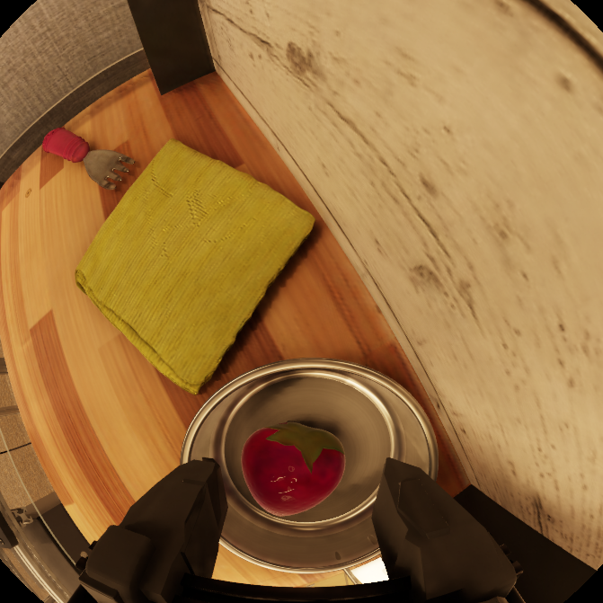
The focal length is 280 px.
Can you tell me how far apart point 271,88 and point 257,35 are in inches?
0.99

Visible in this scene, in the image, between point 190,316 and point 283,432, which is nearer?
point 283,432

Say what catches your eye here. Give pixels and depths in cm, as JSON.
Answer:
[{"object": "folded cloth", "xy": [235, 231], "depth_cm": 12.0}, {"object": "fork", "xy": [105, 166], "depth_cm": 13.4}, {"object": "red strawberry", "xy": [282, 477], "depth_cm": 7.8}]

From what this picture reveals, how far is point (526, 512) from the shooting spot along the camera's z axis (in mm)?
60

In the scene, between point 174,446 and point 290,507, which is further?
point 174,446

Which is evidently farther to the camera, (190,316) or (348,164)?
(190,316)

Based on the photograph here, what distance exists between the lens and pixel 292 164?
0.413ft

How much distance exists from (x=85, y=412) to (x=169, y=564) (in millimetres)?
128

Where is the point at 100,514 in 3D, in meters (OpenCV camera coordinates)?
(-0.127, 0.134, 0.103)

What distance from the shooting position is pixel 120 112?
144mm

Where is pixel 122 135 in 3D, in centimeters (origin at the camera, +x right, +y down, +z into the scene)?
(-12.6, -11.6, 14.0)

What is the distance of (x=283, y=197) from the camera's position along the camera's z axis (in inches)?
4.82

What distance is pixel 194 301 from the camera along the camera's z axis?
4.56 inches

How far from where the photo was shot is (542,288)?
35 mm

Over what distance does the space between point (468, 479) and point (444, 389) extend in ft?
0.24

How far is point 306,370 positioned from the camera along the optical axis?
117 mm

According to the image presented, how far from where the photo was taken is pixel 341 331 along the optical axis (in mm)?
123

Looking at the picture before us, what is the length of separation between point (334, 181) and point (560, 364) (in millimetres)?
89
